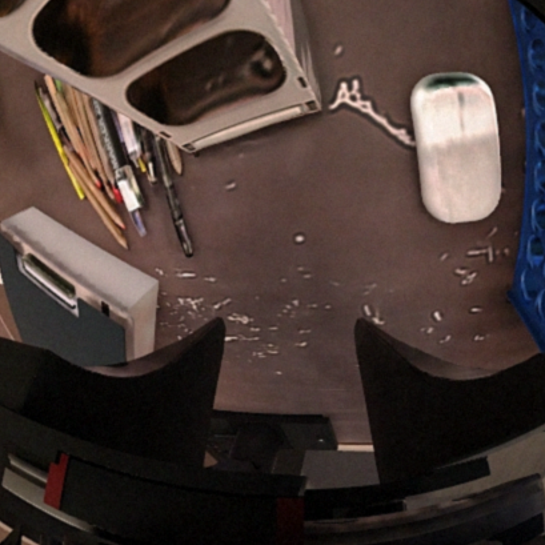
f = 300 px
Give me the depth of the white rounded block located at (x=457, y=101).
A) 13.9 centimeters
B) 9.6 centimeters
A
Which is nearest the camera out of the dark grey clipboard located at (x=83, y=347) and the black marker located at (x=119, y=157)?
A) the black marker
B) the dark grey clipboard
A
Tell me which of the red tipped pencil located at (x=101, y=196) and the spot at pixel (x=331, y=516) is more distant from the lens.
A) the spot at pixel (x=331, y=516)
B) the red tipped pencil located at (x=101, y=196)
B
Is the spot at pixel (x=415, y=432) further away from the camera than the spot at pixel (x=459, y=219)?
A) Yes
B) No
B
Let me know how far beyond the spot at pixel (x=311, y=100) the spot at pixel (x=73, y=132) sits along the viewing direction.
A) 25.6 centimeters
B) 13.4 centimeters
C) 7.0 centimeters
C
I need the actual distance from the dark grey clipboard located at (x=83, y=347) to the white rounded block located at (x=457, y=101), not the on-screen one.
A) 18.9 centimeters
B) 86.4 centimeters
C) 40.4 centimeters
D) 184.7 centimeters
C
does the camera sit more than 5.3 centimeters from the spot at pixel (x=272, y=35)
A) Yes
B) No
A
